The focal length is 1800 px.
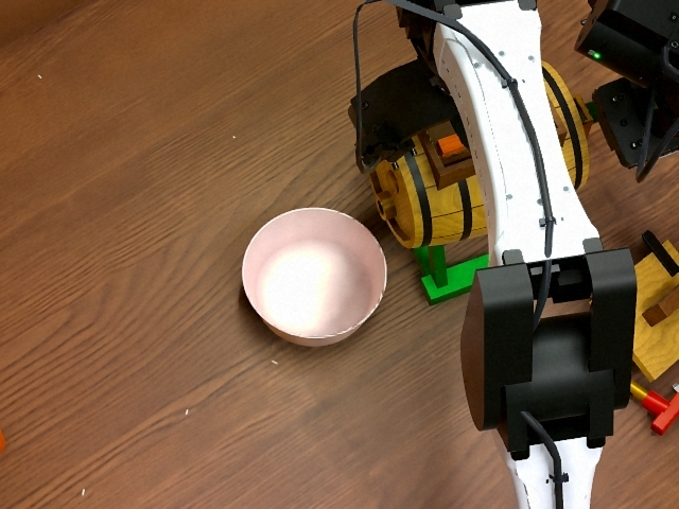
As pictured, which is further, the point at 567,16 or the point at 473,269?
the point at 567,16

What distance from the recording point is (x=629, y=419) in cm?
148.3

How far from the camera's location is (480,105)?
1080mm

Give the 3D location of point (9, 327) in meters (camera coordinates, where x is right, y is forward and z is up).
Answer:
(-0.276, 1.499, -0.061)

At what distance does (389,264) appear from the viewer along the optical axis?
1538mm

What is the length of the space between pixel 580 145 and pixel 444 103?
175 mm

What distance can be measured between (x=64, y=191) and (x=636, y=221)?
19.61 inches

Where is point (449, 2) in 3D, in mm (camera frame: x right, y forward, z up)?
(68, 1109, 156)

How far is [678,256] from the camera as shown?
152.3 centimetres

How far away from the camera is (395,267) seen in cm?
153.7

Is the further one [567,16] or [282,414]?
[567,16]

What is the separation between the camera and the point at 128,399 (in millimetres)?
1475

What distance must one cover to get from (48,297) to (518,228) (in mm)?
591

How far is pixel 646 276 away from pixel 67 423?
0.49 meters

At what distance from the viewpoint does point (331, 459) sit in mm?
1458

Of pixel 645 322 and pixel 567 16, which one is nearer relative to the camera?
pixel 645 322

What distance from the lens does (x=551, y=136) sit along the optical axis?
1070mm
